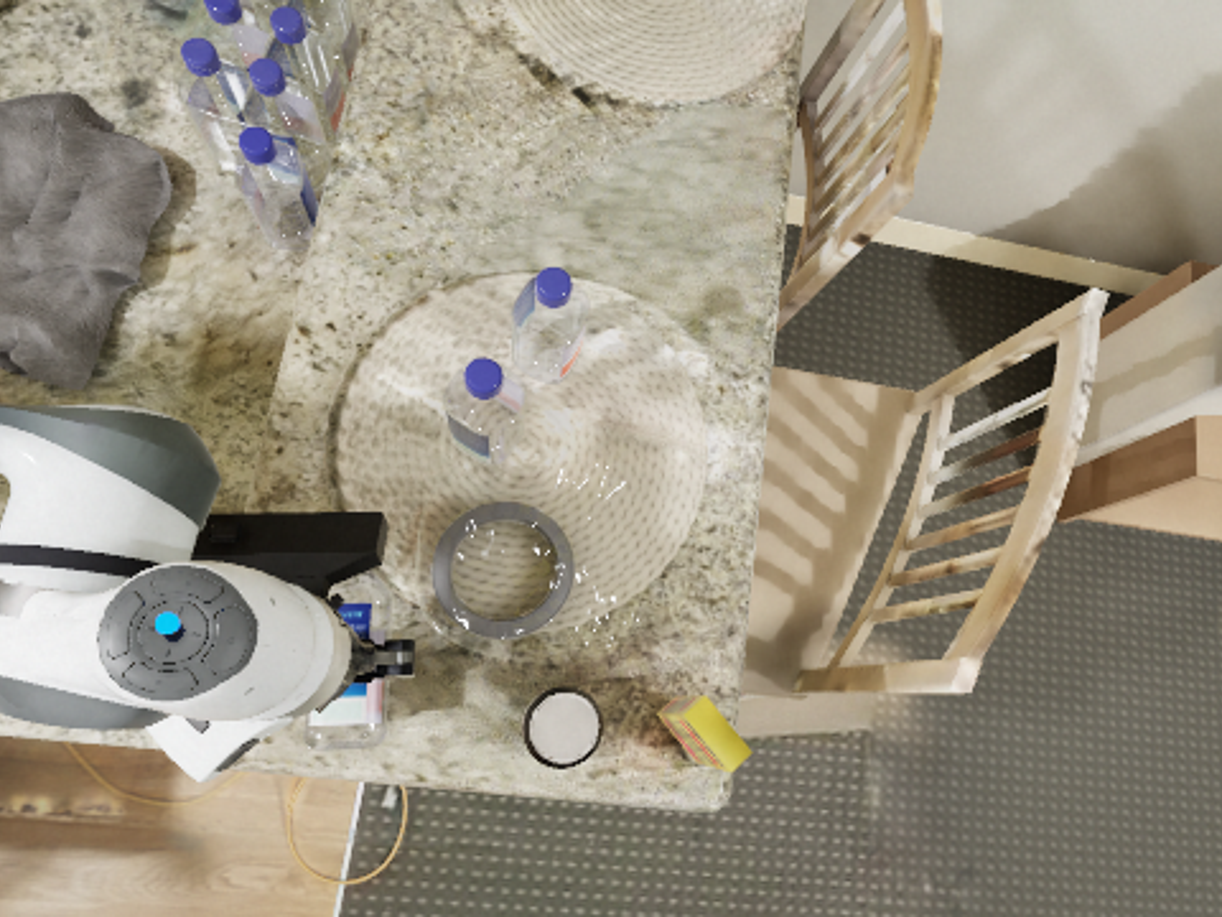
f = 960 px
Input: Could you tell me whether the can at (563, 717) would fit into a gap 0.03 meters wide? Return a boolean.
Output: False
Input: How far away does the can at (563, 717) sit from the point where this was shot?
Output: 0.782 meters.
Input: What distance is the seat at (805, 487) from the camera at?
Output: 1.317 meters.
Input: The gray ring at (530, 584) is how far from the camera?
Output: 0.881 meters.
